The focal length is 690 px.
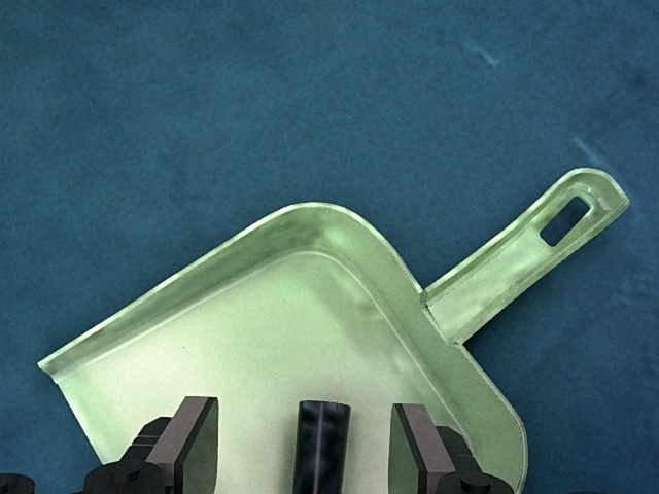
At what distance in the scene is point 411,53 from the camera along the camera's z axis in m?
0.27

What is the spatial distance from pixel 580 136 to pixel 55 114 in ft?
0.64

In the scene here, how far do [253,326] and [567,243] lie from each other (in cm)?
10.4

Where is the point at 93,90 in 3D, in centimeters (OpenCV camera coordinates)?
(-8.9, -5.9, 25.9)

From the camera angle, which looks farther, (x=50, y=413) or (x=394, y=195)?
(x=394, y=195)

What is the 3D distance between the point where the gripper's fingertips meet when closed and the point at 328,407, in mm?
55

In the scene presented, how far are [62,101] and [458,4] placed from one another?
15.8 centimetres

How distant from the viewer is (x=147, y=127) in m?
0.26

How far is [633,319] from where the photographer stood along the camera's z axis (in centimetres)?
23.5

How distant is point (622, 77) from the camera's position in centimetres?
26.6

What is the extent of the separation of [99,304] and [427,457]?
0.479ft

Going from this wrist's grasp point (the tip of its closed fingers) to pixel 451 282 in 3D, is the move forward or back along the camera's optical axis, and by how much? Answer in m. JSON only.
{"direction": "forward", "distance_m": 0.059}

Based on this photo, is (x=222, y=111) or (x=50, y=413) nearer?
(x=50, y=413)

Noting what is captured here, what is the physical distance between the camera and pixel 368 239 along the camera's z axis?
0.21 metres

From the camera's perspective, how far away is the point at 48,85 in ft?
0.85

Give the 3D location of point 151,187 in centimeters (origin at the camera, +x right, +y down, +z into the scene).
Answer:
(-6.3, -2.1, 24.7)

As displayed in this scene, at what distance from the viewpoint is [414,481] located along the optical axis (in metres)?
0.12

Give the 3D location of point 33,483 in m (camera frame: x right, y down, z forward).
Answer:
(-0.045, 0.036, 0.106)

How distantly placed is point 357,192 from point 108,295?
0.09m

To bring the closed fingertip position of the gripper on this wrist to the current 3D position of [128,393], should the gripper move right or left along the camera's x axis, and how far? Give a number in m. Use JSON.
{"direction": "left", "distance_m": 0.059}

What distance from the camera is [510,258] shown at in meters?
0.21

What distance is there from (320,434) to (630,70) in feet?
0.60

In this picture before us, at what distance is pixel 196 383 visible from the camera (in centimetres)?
22.2

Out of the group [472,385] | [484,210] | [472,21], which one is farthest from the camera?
[472,21]

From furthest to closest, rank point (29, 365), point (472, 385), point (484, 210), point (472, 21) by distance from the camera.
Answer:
point (472, 21) > point (484, 210) > point (29, 365) > point (472, 385)

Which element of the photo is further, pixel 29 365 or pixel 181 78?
pixel 181 78

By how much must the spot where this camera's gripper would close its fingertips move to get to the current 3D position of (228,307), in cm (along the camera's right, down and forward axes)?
(-2.8, -2.4, 8.0)
